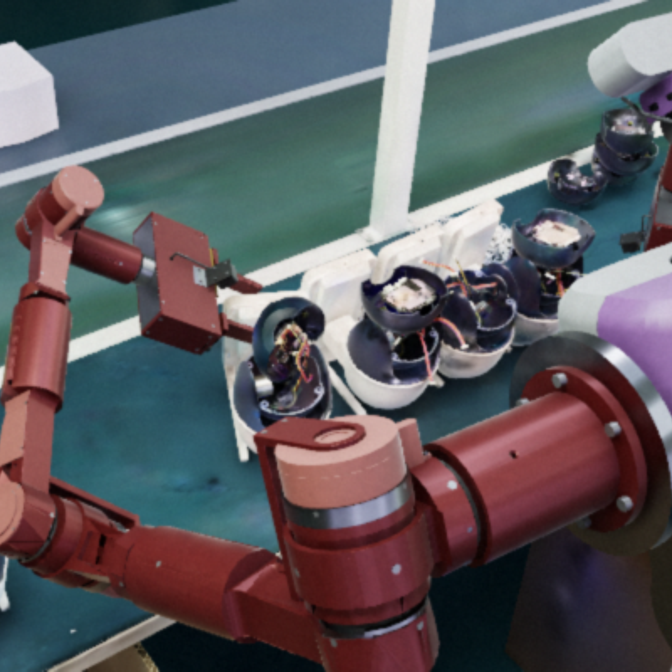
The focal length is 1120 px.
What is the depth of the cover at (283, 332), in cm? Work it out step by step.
Physical size ~ 9.6 cm
Endpoints: (257, 367), (308, 300)
Apparent size = sqrt((308 - 257)**2 + (367 - 300)**2) = 84 px
Depth = focal length * physical size / apparent size = 1120 * 9.6 / 84 = 128.0 cm
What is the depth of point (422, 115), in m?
2.103
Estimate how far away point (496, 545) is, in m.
0.766
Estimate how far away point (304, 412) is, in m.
1.284
